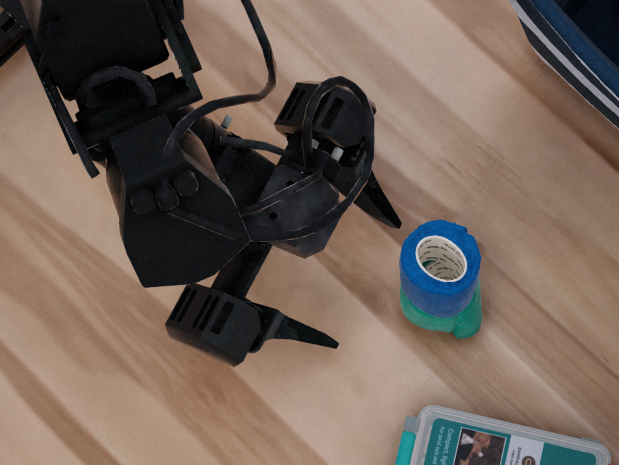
Question: Now determine: the point at (273, 41) or the blue bandage roll @ (448, 303), which is farther from the camera?
Answer: point at (273, 41)

Question: Now determine: the point at (191, 114) or the point at (383, 236), which is farther from the camera?
Answer: point at (383, 236)

Question: What is the depth value of the point at (232, 264), in centimeters? Roughly is fine.
Answer: 99

Question: Q: distance between the blue bandage roll @ (448, 303) and the point at (383, 236), in centimeters? Roughly is fine.
Answer: 12

Question: What depth would a depth sensor at the camera report for the point at (537, 134), in centimeters? Roughly is fine.
Answer: 109

Question: What is the distance between the camera and the point at (323, 267), in centimeters? Roughly is fine.
Answer: 107

